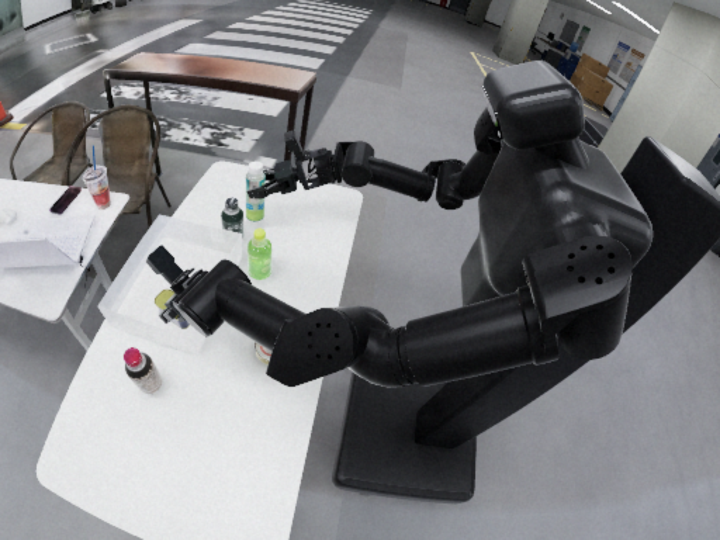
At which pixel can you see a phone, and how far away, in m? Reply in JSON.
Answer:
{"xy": [62, 201], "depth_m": 1.072}

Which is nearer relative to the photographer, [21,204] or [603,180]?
[603,180]

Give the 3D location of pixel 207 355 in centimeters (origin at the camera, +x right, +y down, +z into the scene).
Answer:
(-35.6, 19.8, 77.3)

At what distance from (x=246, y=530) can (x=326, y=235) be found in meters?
0.837

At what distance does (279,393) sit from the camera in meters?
0.755

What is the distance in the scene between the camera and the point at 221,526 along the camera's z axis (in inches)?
21.17

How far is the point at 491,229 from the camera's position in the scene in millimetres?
545

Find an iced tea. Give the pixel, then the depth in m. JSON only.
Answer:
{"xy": [97, 183], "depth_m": 1.015}

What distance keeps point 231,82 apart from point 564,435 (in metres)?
2.491

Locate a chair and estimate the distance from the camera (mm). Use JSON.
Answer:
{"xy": [134, 145], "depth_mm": 1663}

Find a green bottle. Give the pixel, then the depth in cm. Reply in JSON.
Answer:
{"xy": [255, 246], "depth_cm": 85.9}

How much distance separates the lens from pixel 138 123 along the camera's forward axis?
1.584 m

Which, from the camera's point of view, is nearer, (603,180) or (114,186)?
(603,180)

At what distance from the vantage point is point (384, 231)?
93.11 inches

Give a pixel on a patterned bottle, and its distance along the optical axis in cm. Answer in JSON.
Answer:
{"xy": [146, 384], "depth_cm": 63.3}

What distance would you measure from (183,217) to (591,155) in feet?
3.554

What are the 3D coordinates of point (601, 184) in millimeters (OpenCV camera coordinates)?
(332, -117, 410)

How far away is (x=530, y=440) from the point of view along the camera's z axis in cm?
157.8

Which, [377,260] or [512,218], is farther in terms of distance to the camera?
[377,260]

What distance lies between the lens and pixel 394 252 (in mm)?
2255

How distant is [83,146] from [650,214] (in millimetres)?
2548

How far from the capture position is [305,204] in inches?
46.47

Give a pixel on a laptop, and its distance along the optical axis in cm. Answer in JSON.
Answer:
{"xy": [58, 235], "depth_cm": 97.5}
